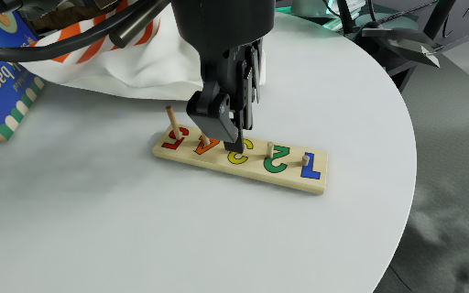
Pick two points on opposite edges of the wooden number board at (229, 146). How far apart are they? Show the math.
Physical size ~ 21.2 cm
Endpoints: (164, 131), (326, 169)
Size in pixels = sqrt((326 - 164)**2 + (169 - 131)**2) = 166 px
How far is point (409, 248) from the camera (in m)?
1.193
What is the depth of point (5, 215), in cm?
26.0
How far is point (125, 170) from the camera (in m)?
0.293
